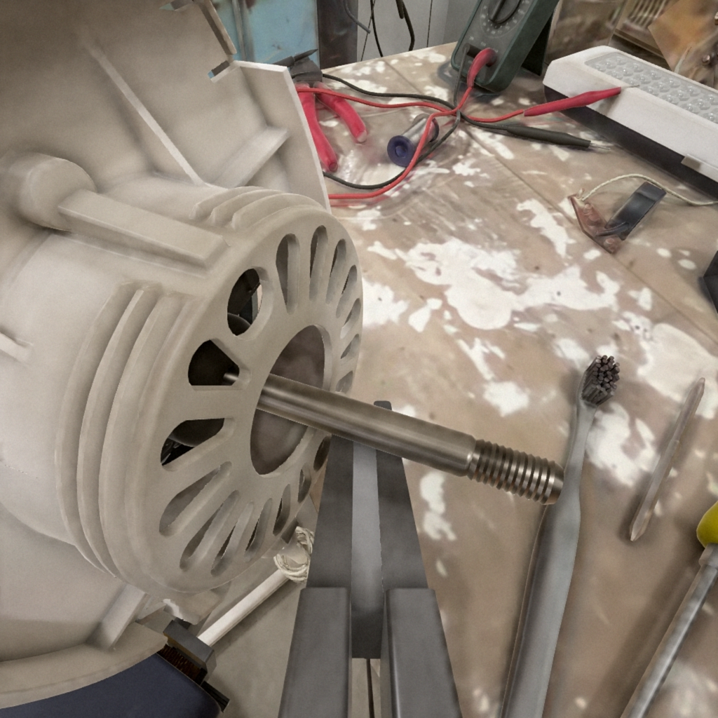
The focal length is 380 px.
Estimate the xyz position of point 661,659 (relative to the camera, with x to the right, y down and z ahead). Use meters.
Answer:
(0.120, 0.119, 0.153)

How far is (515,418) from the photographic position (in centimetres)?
22.5

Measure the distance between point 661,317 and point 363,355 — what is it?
0.21m

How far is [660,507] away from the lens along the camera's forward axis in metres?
0.20

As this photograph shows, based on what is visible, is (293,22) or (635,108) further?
(293,22)

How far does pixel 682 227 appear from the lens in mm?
314

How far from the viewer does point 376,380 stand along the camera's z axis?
238 mm

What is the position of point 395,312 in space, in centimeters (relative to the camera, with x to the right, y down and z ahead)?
(2.5, -3.2, 26.7)

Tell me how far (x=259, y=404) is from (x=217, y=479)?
2.0cm

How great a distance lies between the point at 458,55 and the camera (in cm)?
43.8

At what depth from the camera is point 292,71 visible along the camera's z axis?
43.6cm

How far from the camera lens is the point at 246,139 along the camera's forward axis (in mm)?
87

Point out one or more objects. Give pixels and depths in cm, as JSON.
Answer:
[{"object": "yellow handled screwdriver", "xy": [709, 568], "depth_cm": 17.0}, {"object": "grey toothbrush", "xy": [530, 637], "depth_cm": 16.3}]

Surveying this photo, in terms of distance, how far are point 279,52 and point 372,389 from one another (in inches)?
21.46

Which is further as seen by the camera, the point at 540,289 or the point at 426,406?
the point at 540,289

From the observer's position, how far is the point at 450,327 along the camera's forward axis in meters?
0.26

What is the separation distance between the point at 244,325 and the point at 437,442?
0.155ft

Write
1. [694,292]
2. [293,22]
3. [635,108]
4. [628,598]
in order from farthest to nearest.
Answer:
[293,22]
[635,108]
[694,292]
[628,598]
